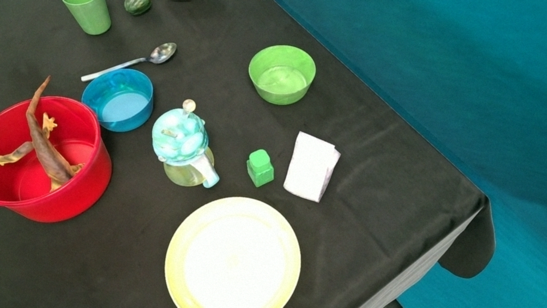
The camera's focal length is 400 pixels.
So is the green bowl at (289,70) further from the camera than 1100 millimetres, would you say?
No
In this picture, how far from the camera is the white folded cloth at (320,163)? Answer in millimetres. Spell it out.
Six hundred twenty-seven millimetres
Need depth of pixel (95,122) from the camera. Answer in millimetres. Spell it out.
Five hundred sixty-five millimetres
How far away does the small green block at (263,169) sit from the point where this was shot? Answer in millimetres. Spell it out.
Five hundred eighty-five millimetres
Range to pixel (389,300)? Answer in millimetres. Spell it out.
Eight hundred three millimetres
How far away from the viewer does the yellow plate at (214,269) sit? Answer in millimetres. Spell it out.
Five hundred forty-six millimetres
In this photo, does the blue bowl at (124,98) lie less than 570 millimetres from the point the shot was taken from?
No
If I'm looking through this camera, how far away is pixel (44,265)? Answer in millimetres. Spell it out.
Five hundred fifty-five millimetres
